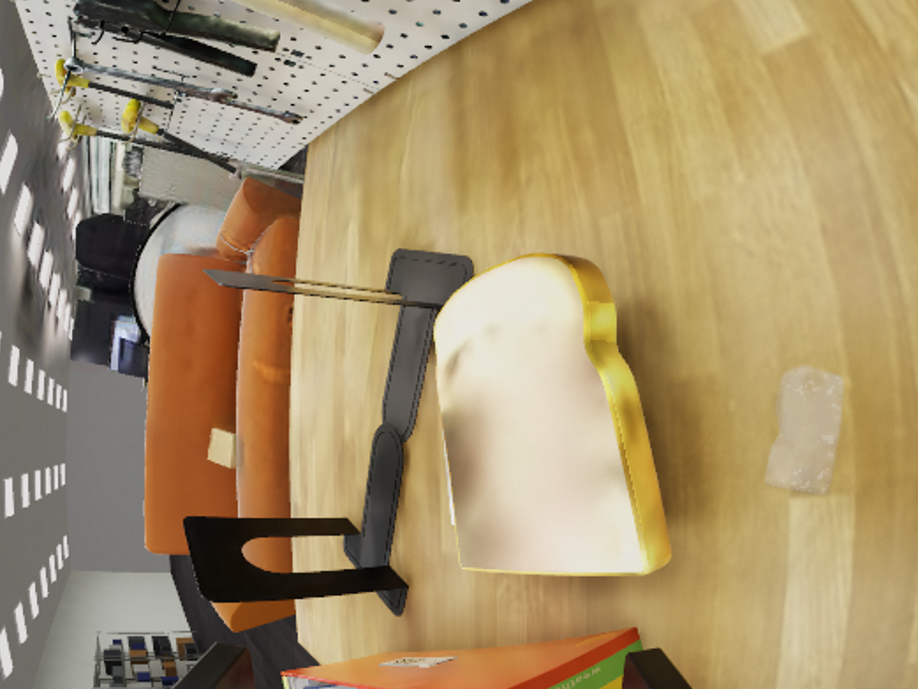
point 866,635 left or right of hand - right
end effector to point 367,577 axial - 26.7 cm
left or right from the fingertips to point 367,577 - left
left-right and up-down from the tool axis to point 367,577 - left: 6.1 cm and down: 8.3 cm
